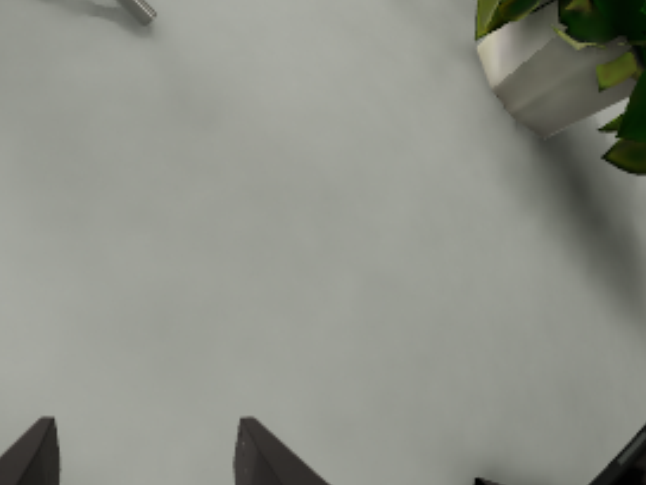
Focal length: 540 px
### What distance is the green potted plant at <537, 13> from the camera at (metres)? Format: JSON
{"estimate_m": 0.409}

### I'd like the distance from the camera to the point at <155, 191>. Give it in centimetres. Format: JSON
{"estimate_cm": 21.6}

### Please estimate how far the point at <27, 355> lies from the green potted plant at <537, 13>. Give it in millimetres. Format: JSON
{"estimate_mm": 443}

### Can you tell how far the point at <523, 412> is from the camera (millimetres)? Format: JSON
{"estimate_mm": 313}

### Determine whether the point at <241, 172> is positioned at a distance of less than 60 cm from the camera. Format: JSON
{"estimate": true}

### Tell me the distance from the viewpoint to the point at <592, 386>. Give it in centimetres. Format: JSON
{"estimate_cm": 38.2}

